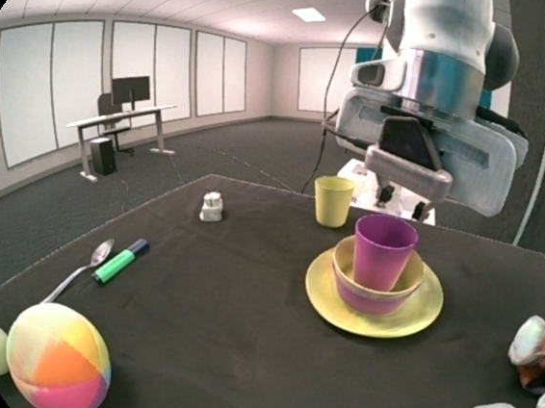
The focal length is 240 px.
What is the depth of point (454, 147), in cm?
17.8
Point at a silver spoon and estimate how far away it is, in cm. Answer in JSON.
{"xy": [105, 248], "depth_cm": 33.2}
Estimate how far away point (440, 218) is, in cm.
169.1
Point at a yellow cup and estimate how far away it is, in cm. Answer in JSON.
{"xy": [337, 203], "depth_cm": 42.4}
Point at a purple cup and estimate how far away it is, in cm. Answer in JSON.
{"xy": [391, 243], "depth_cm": 29.8}
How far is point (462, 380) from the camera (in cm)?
16.0
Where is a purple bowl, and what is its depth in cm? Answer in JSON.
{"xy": [381, 308], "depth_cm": 24.1}
